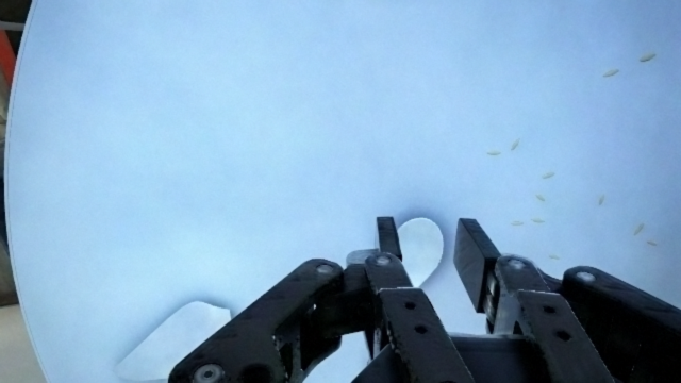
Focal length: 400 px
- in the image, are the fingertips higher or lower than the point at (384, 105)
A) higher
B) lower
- B
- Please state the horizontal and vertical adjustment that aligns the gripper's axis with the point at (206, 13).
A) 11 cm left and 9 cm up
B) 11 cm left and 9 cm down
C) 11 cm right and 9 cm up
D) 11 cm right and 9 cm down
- A
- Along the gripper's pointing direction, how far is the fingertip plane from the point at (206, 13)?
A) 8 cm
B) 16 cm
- A
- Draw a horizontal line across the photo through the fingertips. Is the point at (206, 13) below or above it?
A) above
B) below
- A
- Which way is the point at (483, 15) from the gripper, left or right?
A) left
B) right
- B
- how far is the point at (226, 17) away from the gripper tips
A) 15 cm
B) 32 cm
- A
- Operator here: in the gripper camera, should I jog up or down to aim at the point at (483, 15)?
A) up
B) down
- A
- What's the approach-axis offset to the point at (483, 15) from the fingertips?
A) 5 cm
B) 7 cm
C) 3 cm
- B
